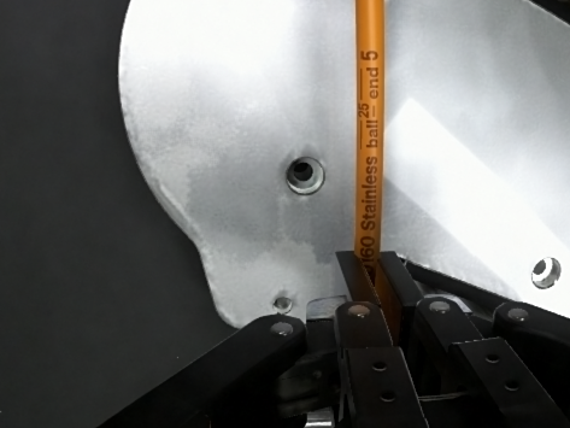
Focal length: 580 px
The camera sees pixel [387, 257] at a depth of 17.0 cm.
The vector from pixel [387, 257] to pixel [3, 347] has a length of 16.4 cm.
The camera is separated from pixel [503, 71] by 18.3 cm.
